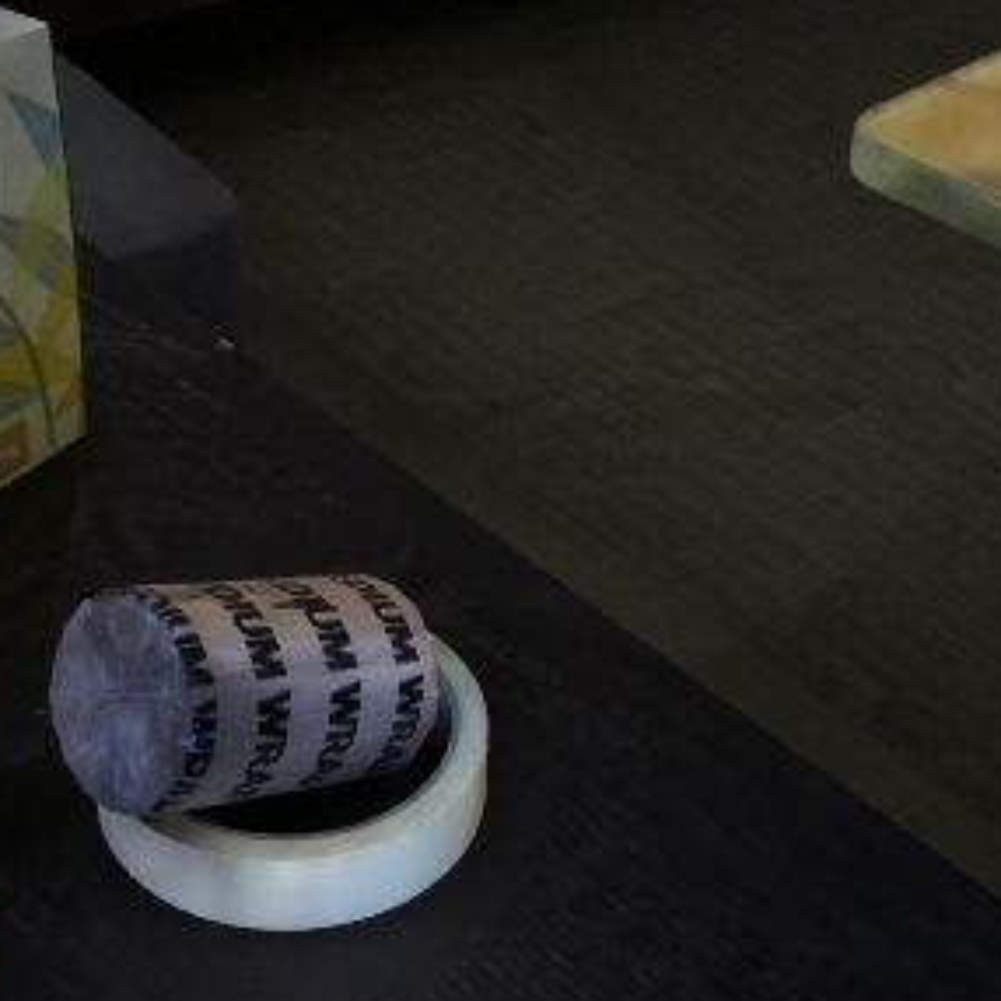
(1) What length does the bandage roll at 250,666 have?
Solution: 9 cm
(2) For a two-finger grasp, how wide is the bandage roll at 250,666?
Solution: 5 cm
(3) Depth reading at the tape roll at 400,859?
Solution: 45 cm
